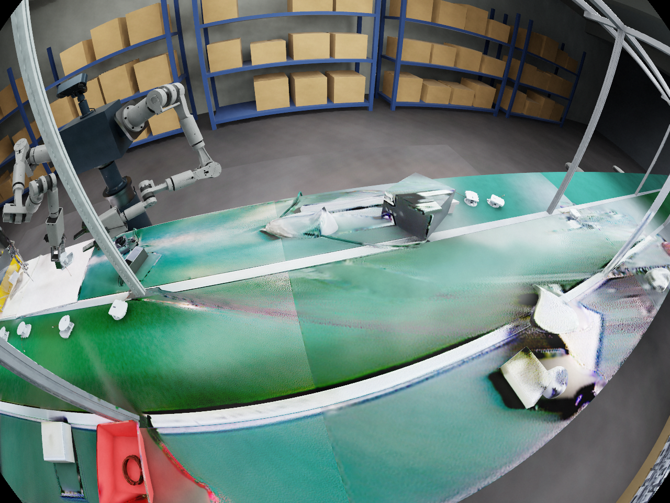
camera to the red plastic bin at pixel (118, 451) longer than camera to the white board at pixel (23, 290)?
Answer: No.
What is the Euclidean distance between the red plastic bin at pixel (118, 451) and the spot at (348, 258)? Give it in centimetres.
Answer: Approx. 94.7 cm.
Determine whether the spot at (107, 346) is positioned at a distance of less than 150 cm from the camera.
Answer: Yes.
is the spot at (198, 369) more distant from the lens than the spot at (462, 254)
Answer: No.
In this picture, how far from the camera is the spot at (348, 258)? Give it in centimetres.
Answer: Approx. 91.9 cm.
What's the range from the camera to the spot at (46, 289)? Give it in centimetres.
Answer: Approx. 74.4 cm.
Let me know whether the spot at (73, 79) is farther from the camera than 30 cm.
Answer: Yes.
